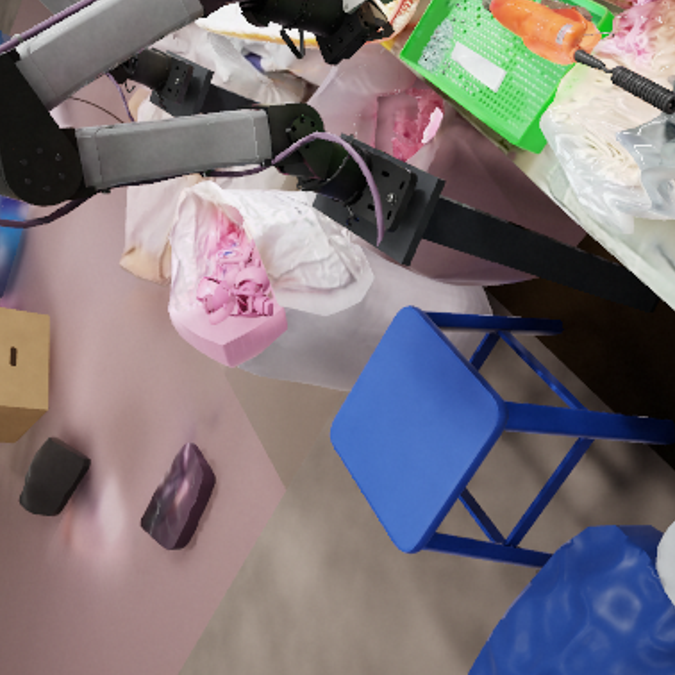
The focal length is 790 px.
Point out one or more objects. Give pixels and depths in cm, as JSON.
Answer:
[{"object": "blue stool", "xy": [399, 427], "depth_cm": 119.5}]

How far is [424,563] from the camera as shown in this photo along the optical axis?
164.8cm

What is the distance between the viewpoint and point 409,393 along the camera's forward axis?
1.188 meters

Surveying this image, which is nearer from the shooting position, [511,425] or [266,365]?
[511,425]

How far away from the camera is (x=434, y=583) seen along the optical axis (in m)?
1.617

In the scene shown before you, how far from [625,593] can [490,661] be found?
0.838ft

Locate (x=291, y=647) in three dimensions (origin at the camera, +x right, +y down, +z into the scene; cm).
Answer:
(-10.3, 73.4, 194.7)

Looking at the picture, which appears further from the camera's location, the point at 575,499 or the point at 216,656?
the point at 216,656

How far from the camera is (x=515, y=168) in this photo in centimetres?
120.5

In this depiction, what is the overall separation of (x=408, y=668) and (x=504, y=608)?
291 millimetres

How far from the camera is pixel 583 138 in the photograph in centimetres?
69.5

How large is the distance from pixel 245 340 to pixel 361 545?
69.6 centimetres

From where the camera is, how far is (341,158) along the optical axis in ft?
2.853

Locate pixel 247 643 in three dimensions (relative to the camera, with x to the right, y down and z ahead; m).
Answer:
(-0.224, 0.776, 2.093)

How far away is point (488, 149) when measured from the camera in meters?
1.153

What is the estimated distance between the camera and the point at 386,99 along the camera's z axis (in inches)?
56.08

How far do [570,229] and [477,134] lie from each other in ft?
1.128
